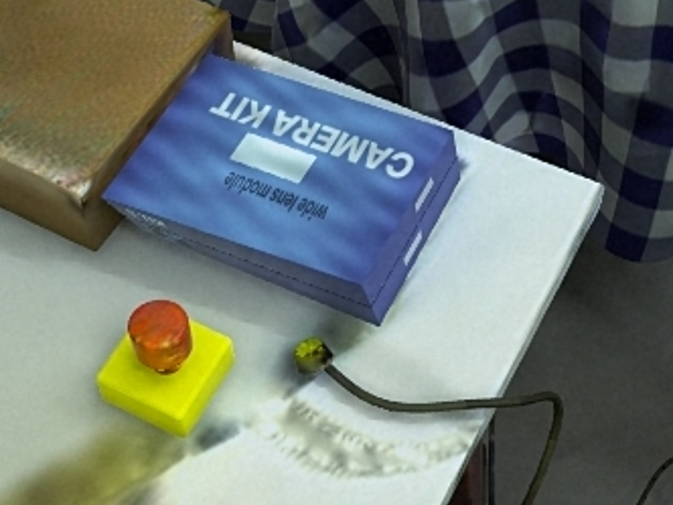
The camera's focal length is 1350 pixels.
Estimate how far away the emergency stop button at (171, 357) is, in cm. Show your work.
Physical span: about 7.6 cm
Edge pixels: (138, 417), (193, 320)
Span in the image = sqrt((193 - 138)^2 + (417 - 320)^2) = 112 px
Distance from the camera = focal length * physical span / span in the image = 1350 * 7.6 / 112 = 91.6 cm
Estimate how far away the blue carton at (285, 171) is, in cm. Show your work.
Physical span: about 20.4 cm
Edge pixels: (156, 123), (419, 221)
Span in the image = sqrt((419 - 156)^2 + (221 - 123)^2) = 281 px
Distance from the camera = focal length * physical span / span in the image = 1350 * 20.4 / 281 = 98.0 cm
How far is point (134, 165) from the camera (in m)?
0.959
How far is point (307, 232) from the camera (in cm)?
93.1
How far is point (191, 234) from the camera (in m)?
0.948
